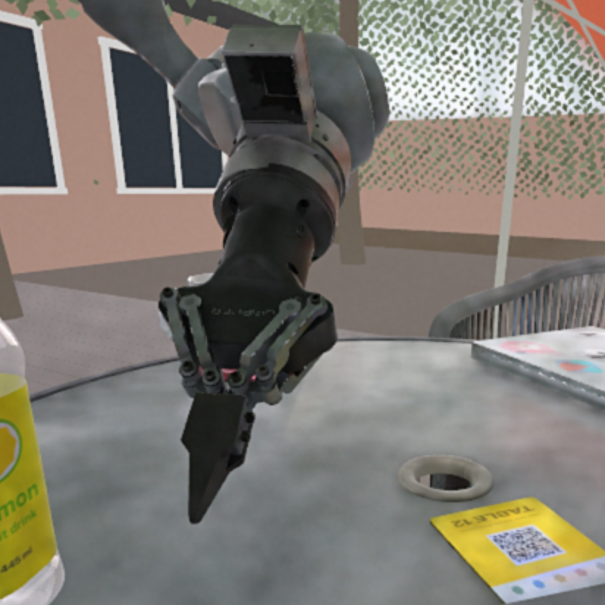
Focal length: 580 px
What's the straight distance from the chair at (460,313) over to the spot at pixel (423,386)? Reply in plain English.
44.7 cm
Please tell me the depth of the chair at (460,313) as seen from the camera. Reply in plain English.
Maybe 101.2 cm.
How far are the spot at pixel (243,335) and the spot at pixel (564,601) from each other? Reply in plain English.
roughly 19.7 cm
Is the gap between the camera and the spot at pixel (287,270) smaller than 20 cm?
No.
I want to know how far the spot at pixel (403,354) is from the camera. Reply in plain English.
About 71.8 cm from the camera.
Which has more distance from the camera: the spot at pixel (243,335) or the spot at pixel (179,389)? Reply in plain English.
Looks like the spot at pixel (179,389).
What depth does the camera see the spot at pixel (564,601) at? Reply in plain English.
The camera is 23.2 cm from the spot at pixel (564,601).
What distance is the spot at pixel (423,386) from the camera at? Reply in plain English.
Roughly 59.7 cm from the viewpoint.
